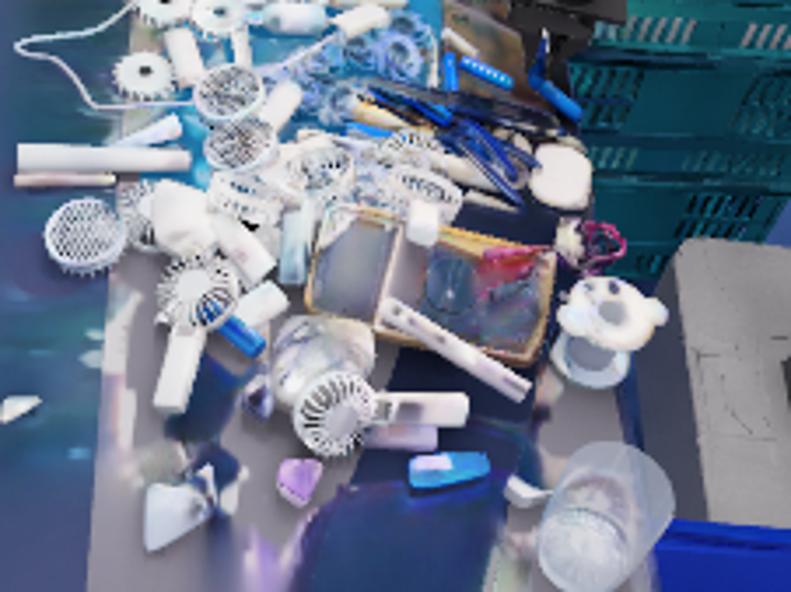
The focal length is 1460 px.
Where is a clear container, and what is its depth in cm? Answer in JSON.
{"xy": [582, 551], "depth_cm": 97.9}
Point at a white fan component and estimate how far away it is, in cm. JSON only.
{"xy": [169, 211], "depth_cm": 115.9}
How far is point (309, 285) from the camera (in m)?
1.125
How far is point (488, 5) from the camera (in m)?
1.427
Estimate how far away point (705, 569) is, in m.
1.254
